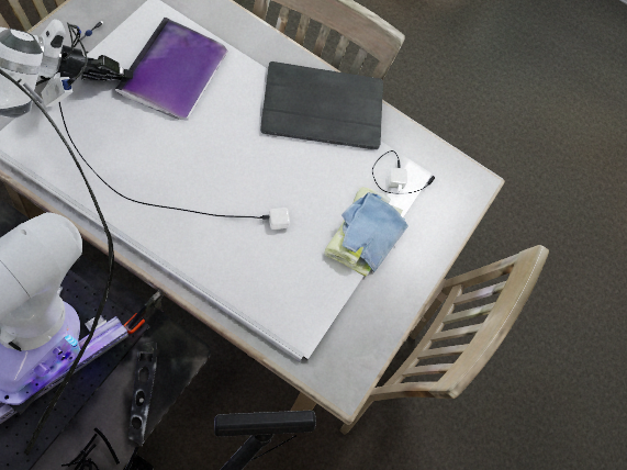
(1) What's the distance from my viewpoint to the chair at pixel (521, 265)? Roughly is fine.
Solution: 180 cm
(2) What's the distance from my viewpoint to the purple notebook at pixel (186, 68)? Roughly is fine.
Solution: 196 cm
(3) What's the distance from my viewpoint to the spot at pixel (68, 73)? Roughly is fine.
Solution: 182 cm
(4) What's the distance from my viewpoint to the spot at pixel (234, 29)? Roughly is fine.
Solution: 206 cm
(5) What's the distance from my viewpoint to the spot at pixel (479, 438)? Roughly is fine.
Solution: 247 cm
